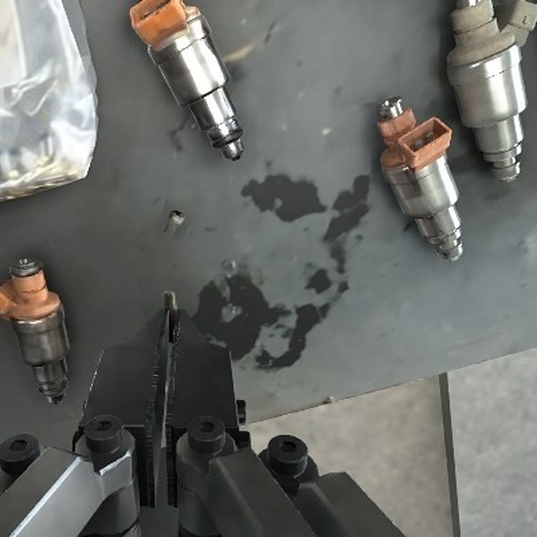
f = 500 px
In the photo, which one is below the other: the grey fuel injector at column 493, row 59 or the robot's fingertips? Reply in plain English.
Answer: In the photo, the robot's fingertips are below the grey fuel injector at column 493, row 59.
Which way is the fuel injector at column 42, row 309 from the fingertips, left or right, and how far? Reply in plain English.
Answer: It's 62 millimeters to the left.
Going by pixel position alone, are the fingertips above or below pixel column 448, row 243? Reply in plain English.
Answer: The fingertips appear below pixel column 448, row 243 in the image.
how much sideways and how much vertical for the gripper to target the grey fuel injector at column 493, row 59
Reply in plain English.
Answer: Just 114 millimeters to the right and 71 millimeters up.
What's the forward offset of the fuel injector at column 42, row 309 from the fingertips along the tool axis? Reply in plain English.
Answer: Looks like 65 millimeters.
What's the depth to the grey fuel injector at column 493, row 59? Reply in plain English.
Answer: 181 millimeters, roughly.
